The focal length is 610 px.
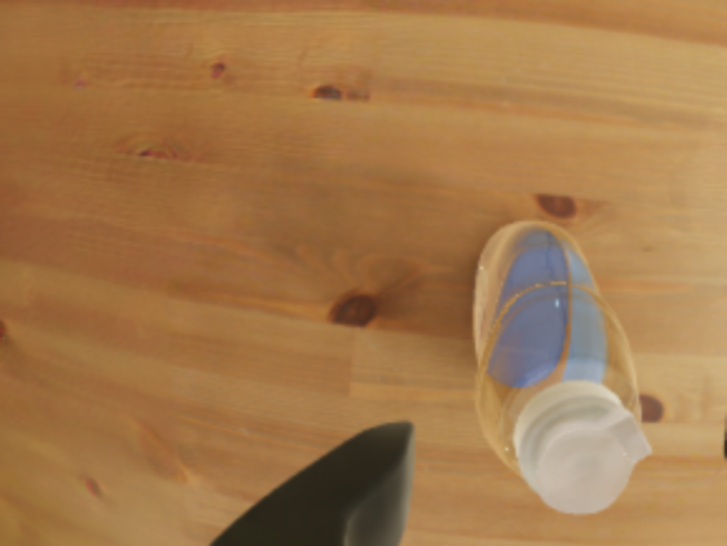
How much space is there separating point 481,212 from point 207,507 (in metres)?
0.286

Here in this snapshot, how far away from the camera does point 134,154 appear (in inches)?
15.76

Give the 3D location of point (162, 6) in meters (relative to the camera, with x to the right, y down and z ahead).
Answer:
(-0.144, -0.181, 0.385)

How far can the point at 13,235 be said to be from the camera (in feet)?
1.406

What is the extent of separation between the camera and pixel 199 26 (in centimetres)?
38.1

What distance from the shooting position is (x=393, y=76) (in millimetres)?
362

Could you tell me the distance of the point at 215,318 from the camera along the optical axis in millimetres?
402

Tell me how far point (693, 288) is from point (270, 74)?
30.1 cm

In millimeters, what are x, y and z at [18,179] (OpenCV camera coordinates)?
(-268, -63, 422)

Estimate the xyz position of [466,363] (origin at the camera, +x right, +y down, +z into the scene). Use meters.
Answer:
(0.063, 0.057, 0.375)

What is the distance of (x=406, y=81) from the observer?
361 millimetres

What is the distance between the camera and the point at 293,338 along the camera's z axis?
39.3 centimetres

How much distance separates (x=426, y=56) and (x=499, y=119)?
59 millimetres

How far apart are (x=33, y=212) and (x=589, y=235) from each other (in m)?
0.394

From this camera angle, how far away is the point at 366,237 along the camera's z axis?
377mm

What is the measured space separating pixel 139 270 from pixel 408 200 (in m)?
0.192

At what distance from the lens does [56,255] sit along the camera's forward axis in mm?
422
